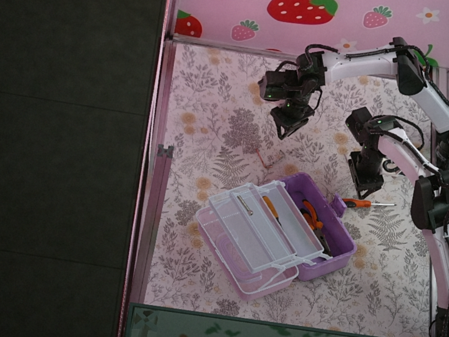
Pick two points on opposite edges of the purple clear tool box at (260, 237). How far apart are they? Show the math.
Actual size ≈ 36.0 cm
Endpoints: (212, 254), (347, 207)
Size in the image = √((347 − 212)² + (254 − 207)²) = 143 px
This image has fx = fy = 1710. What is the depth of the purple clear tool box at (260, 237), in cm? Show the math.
Distance = focal length × actual size / size in the image = 1710 × 36.0 / 143 = 430.5 cm
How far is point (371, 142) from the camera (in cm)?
410.9
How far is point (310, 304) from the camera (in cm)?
414.3
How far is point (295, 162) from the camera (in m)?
4.416
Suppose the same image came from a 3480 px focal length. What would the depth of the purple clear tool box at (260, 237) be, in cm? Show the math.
Distance = focal length × actual size / size in the image = 3480 × 36.0 / 143 = 876.1 cm
